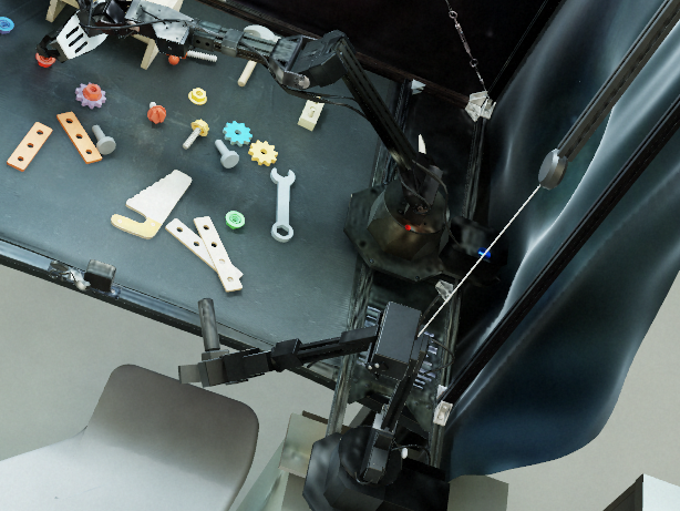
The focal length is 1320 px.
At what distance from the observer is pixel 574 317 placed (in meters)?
1.882

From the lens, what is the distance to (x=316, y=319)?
2.229 meters

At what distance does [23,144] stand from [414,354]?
845mm

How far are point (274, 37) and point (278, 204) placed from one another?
0.409 m

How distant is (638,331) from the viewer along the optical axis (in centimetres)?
172.6

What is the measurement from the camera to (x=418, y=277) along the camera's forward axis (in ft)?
7.560

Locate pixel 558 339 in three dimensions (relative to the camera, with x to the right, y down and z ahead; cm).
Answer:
(31.8, 12.2, 192.0)

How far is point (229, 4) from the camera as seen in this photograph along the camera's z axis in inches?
101.98

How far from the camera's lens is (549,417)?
6.469 feet

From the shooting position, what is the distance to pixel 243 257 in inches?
88.65

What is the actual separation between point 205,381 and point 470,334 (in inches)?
28.20

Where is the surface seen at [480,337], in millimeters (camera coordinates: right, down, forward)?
(254, 149, 2401)

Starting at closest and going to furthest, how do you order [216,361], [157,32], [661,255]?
[661,255] → [216,361] → [157,32]

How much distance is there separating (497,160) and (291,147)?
0.430 m

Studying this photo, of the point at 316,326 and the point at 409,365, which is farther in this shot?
the point at 316,326

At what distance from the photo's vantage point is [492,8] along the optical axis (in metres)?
2.517
